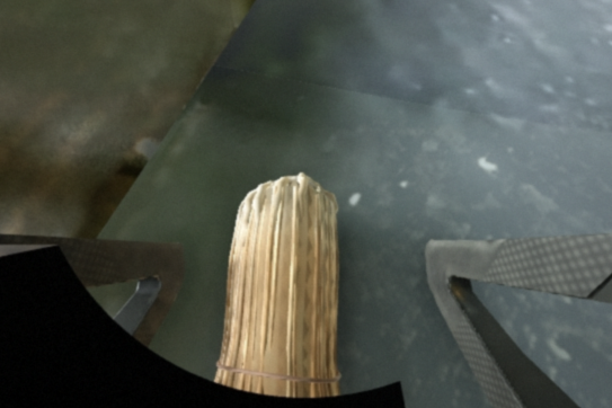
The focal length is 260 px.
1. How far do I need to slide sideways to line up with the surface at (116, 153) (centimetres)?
Close to 21.6 centimetres left.
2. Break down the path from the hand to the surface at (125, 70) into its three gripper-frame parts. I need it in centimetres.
The move is 20.3 centimetres left, 12.7 centimetres up and 21.3 centimetres forward.
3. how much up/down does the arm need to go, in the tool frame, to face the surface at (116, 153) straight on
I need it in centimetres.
Roughly 3.3 centimetres up.
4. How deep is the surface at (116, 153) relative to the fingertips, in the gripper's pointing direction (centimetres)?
Around 20.7 centimetres forward.
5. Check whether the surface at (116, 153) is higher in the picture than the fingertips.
Yes.
